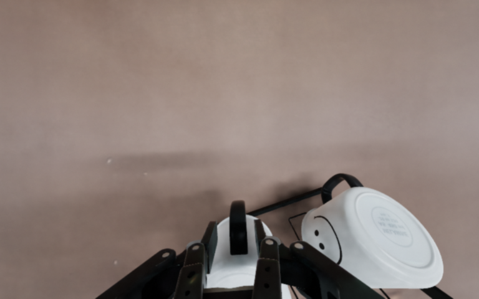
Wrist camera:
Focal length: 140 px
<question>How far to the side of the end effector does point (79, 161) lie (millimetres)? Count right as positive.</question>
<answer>-279</answer>
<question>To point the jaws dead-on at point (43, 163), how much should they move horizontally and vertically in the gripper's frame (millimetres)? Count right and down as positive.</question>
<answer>(-339, -62)</answer>
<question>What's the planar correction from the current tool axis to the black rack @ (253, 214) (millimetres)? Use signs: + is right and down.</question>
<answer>(26, 33)</answer>
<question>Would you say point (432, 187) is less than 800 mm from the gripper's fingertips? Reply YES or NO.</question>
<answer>YES</answer>
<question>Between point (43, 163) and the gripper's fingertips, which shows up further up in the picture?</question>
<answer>point (43, 163)</answer>
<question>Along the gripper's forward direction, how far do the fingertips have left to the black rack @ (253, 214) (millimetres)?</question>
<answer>118</answer>
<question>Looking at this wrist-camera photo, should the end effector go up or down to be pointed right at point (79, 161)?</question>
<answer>up</answer>
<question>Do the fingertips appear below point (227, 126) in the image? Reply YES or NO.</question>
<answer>YES</answer>
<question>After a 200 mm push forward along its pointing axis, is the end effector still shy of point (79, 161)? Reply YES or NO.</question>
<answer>NO</answer>
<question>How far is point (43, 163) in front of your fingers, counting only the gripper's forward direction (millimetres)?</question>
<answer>96</answer>
